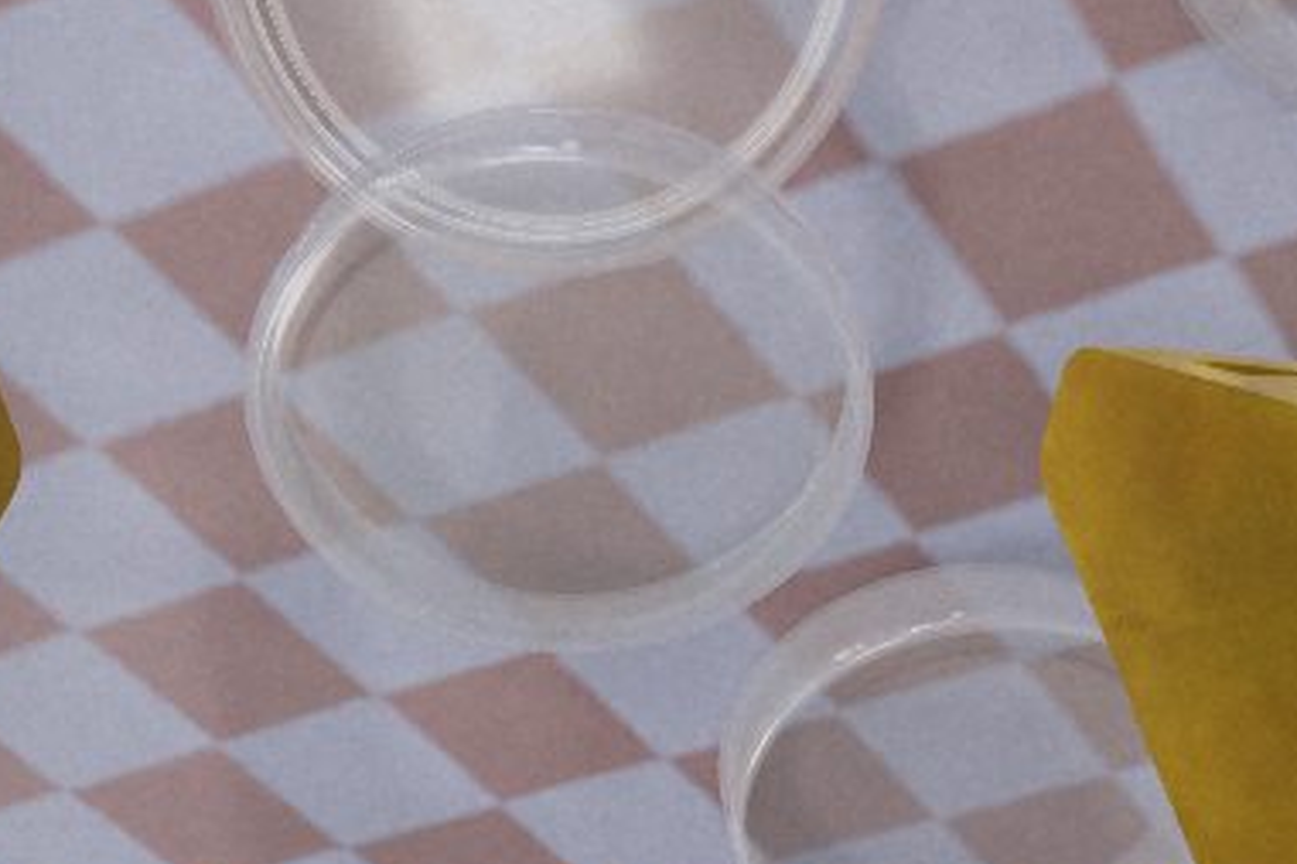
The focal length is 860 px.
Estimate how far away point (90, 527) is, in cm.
14.5
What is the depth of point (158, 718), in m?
0.16
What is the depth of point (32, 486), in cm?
14.2
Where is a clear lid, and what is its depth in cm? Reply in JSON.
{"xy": [462, 445], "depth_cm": 11.7}
